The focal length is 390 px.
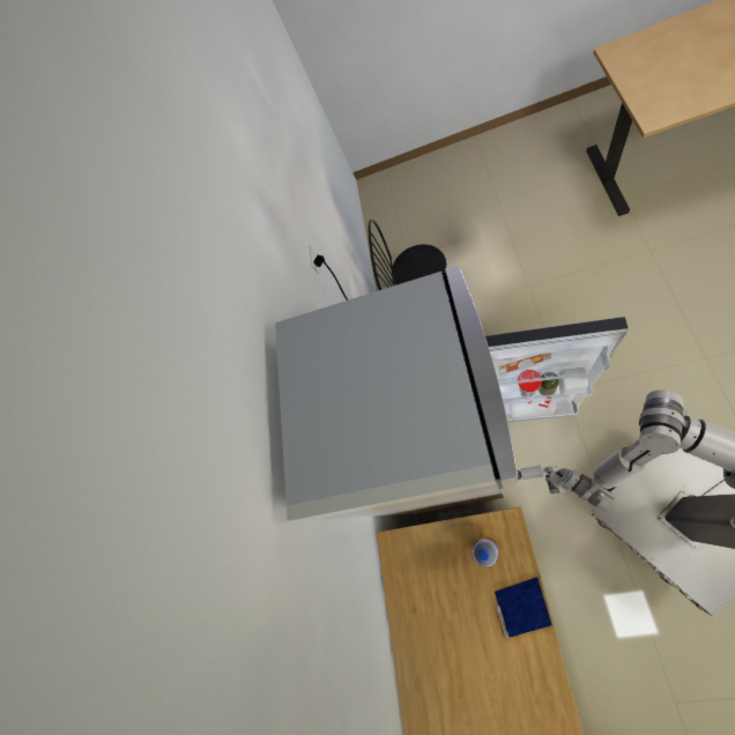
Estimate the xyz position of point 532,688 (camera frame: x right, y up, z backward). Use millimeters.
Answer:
(575, -1109, -1290)

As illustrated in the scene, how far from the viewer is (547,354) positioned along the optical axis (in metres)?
1.457

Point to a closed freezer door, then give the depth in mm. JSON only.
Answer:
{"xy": [495, 427], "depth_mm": 854}

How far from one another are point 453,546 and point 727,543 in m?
0.967

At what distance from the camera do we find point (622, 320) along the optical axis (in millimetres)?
1313

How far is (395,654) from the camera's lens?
1.467 meters

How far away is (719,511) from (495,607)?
851 millimetres

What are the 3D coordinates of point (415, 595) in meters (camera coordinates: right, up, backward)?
(0.196, -0.902, -1.510)

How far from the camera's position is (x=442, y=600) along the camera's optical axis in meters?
1.473

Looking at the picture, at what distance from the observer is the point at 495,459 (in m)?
0.836

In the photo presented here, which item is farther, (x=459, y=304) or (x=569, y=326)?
(x=569, y=326)

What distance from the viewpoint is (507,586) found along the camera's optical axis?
4.632 feet

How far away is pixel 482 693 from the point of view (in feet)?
4.374

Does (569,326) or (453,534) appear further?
(453,534)

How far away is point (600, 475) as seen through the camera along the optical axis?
1105 mm

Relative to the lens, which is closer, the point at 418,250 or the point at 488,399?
the point at 488,399

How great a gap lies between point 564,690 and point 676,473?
1.064 meters

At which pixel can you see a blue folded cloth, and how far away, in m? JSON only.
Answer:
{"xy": [516, 615], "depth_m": 1.367}

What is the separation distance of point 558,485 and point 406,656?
0.872m
